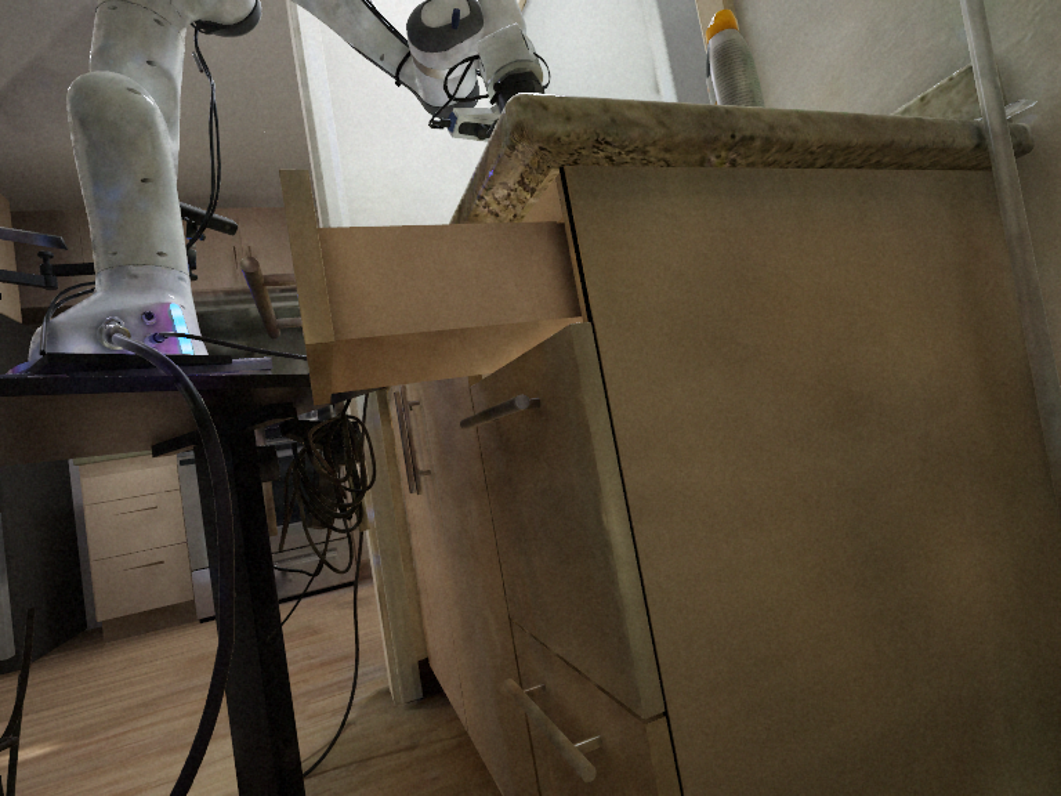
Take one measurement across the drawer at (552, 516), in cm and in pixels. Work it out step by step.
Actual size: about 27.9 cm
Edges: (522, 355), (582, 672)
Size in the image = sqrt((582 - 522)^2 + (672 - 355)^2) = 323 px
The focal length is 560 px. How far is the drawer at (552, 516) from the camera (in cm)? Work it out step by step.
Depth = focal length * actual size / size in the image = 560 * 27.9 / 323 = 48.4 cm
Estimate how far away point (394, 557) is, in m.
1.434
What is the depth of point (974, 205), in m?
0.586
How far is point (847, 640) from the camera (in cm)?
45.2
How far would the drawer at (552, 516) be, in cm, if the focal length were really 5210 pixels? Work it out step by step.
Depth = focal length * actual size / size in the image = 5210 * 27.9 / 323 = 450.0 cm
